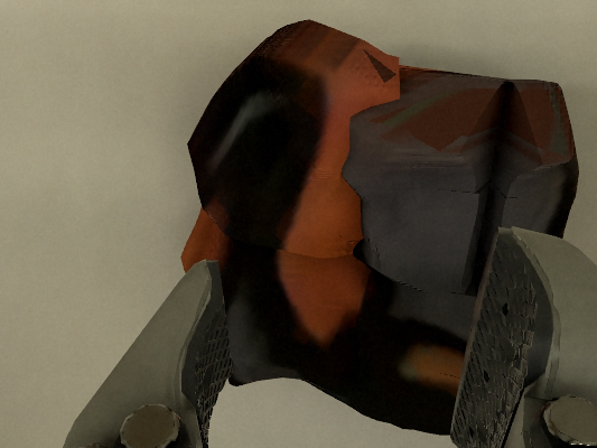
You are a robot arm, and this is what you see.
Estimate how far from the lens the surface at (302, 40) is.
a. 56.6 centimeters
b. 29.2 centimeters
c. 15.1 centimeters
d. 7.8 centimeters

c

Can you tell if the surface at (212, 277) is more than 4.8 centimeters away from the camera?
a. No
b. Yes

b

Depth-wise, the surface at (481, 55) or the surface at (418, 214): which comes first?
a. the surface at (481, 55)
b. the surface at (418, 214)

b

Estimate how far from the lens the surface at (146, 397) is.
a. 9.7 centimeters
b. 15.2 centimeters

a

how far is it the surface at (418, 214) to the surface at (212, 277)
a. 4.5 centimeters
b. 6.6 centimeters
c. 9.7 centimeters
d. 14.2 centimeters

b

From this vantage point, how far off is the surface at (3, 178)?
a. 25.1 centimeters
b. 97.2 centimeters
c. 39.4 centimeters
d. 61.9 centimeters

a

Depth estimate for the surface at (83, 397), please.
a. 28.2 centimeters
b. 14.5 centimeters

a

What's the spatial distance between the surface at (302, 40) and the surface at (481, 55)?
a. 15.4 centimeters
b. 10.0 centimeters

b

